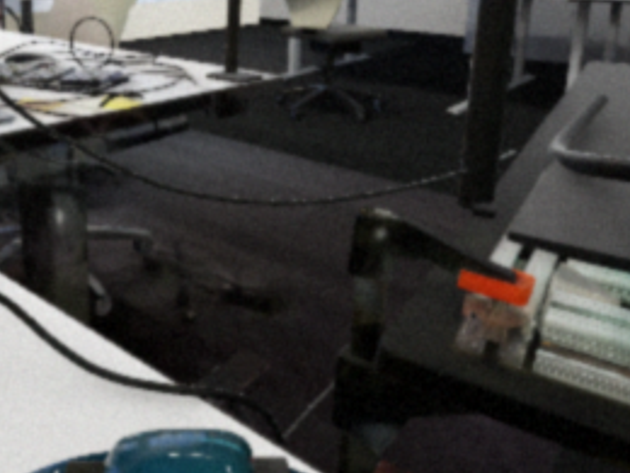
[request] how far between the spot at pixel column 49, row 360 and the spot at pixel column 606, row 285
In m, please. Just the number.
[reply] 0.35
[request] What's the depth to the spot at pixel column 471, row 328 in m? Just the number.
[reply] 0.44
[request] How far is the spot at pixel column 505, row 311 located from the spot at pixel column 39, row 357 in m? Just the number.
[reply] 0.28
